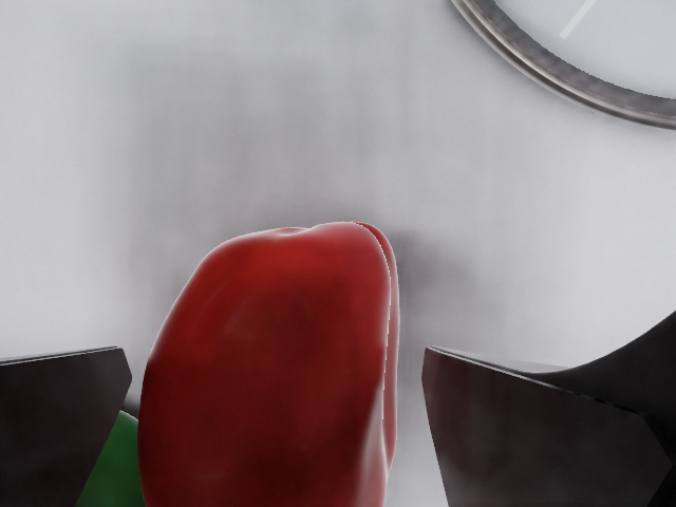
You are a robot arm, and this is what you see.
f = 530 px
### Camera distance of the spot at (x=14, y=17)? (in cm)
Approximately 15.1 cm.

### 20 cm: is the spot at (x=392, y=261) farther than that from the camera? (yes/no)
no

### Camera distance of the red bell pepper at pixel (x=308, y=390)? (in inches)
It's 4.2 in away.

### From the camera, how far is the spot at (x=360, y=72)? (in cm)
It's roughly 14.5 cm from the lens.

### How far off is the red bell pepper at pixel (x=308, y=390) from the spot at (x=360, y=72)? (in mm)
Around 87 mm.

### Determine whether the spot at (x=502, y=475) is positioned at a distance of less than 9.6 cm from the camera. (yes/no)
yes

